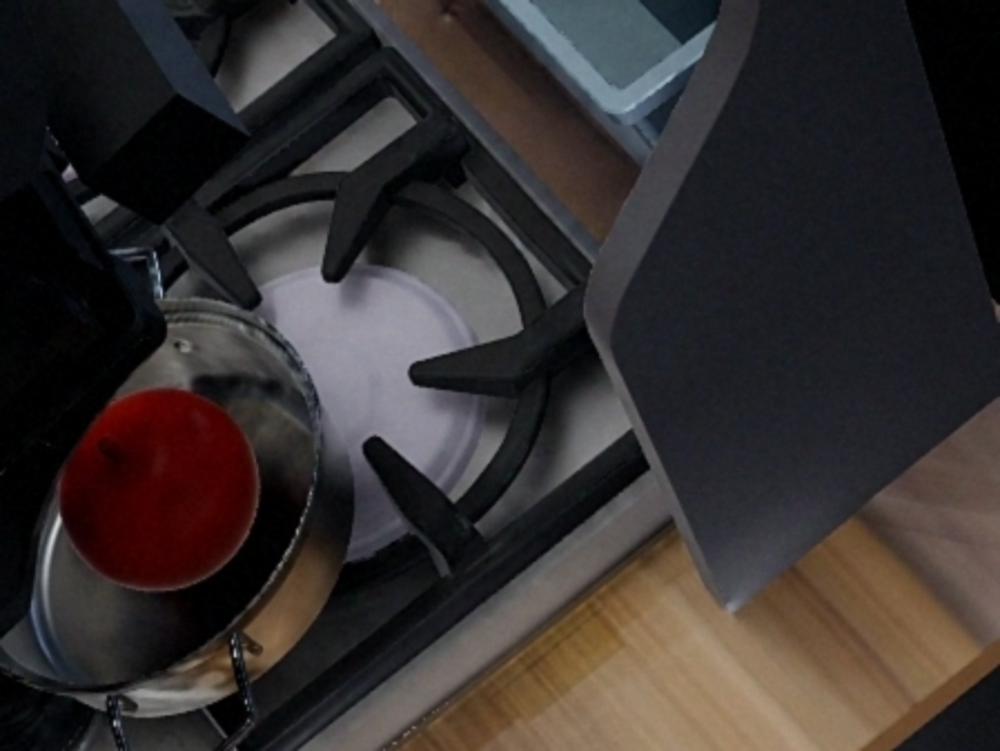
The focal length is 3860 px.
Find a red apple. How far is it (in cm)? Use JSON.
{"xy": [132, 495], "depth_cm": 85.9}
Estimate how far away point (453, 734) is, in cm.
89.2
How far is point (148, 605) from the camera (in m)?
0.894
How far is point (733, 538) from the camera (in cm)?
85.8
